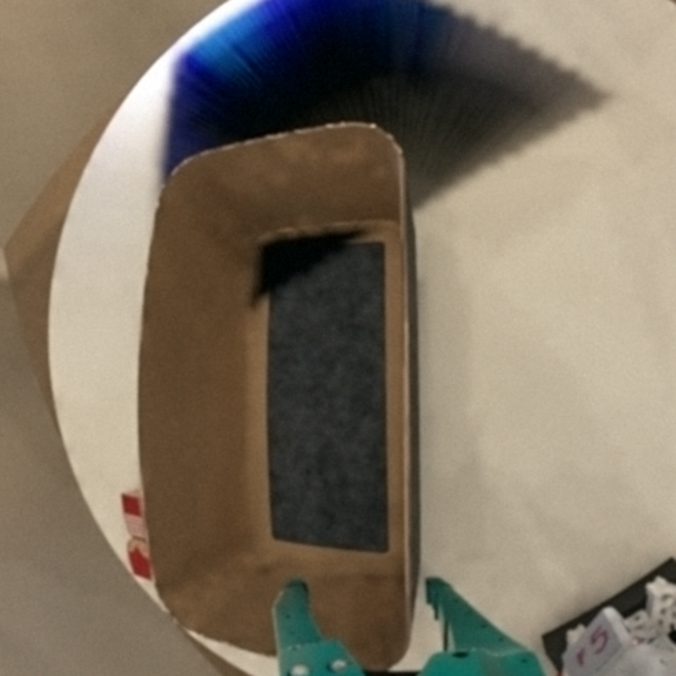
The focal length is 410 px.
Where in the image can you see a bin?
(295, 372)

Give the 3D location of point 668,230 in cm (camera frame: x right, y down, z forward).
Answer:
(21.1, -6.6, 19.5)

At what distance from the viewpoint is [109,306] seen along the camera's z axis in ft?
1.08

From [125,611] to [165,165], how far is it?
1.38 meters

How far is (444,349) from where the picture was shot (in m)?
0.24

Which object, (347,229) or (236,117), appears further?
(236,117)

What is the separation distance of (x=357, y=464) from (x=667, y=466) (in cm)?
19.4

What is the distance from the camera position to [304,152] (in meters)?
0.19

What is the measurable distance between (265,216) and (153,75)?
0.931ft

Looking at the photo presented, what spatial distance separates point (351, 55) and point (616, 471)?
0.36 meters

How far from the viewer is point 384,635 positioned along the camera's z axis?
0.543 ft

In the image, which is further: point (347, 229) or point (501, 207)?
point (347, 229)

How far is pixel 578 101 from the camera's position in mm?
221

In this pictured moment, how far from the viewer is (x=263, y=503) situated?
0.26m

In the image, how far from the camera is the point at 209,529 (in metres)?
0.23

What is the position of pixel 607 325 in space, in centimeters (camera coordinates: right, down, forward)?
(15.9, -0.5, 20.6)

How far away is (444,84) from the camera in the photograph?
254mm

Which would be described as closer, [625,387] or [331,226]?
[625,387]
